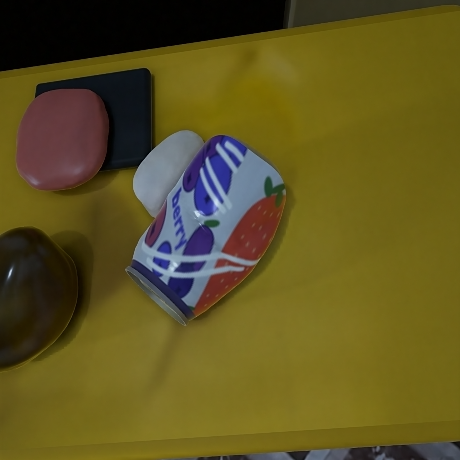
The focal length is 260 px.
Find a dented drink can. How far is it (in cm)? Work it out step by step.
Position in the image: (187, 255)
Endpoints: (160, 306), (263, 155)
Size in pixels = √((263 - 160)² + (306 - 155)²) = 183 px
Actual size ≈ 11.6 cm
Depth = focal length · actual size / size in pixels = 260 · 11.6 / 183 = 16.5 cm
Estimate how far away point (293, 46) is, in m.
0.259
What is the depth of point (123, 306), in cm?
20.4
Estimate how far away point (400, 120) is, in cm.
22.7
